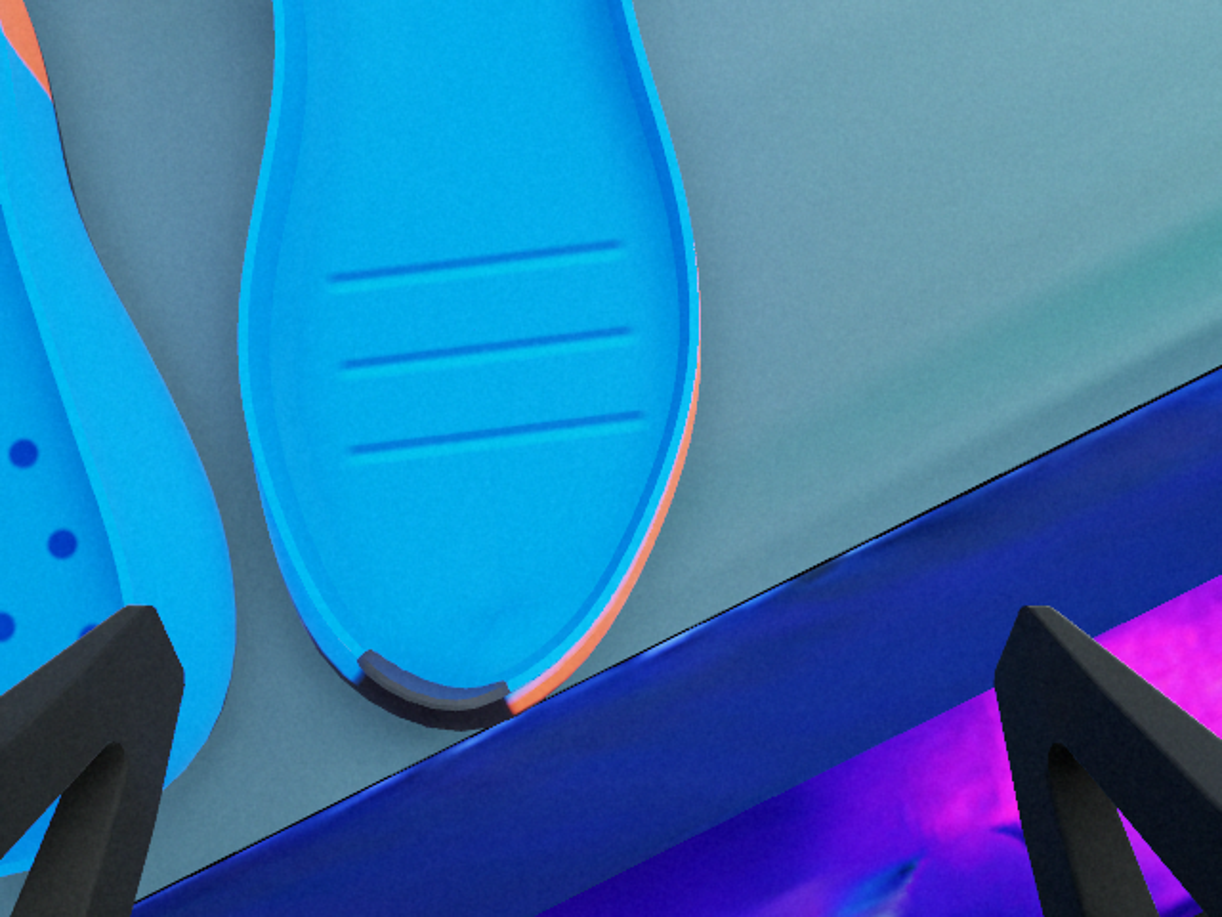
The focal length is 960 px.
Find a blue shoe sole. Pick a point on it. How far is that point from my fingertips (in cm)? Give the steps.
Where the fingertips would meet: pixel (588, 639), depth: about 11.4 cm
Blue shoe sole: pixel (390, 214), depth: about 18.8 cm
Forward = object depth - fingertip depth = 18.8 - 11.4 = 7.4 cm
Right of the fingertips: about -4.1 cm
Down from the fingertips: about -6.9 cm
Straight-line distance = sqrt(forward^2 + right^2 + down^2) = sqrt(7.4^2 + (-4.1)^2 + (-6.9)^2) = 10.9 cm
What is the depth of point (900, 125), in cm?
20.8
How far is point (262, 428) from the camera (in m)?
0.18
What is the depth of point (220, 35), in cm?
20.8
